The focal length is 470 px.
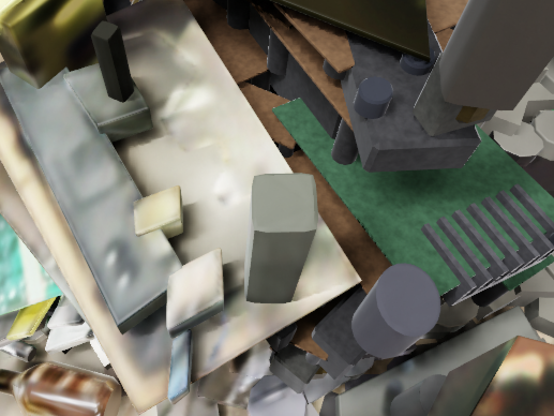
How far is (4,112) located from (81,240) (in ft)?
0.237

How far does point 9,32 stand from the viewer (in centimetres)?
14.6

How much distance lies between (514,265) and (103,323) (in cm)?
14.0

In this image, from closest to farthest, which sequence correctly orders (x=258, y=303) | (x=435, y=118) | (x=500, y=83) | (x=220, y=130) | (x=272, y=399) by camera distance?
(x=500, y=83)
(x=435, y=118)
(x=258, y=303)
(x=220, y=130)
(x=272, y=399)

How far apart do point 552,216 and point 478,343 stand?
0.104m

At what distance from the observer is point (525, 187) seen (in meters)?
0.186

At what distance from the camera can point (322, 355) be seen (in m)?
0.172

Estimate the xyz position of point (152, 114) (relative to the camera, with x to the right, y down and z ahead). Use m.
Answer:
(-0.050, -0.037, 0.183)

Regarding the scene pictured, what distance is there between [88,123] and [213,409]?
148 mm

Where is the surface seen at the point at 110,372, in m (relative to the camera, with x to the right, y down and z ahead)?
(-0.088, 0.087, 0.238)

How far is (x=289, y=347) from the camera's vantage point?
0.625 ft

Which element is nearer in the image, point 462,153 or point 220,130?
point 462,153

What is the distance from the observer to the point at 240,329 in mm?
156

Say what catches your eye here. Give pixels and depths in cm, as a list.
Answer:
- brown bottle (81, 400): 20.2 cm

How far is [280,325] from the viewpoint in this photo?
0.158 m

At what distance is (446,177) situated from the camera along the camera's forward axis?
185mm

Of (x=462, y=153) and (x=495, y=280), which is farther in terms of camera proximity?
(x=495, y=280)

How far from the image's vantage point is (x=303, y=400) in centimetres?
23.1
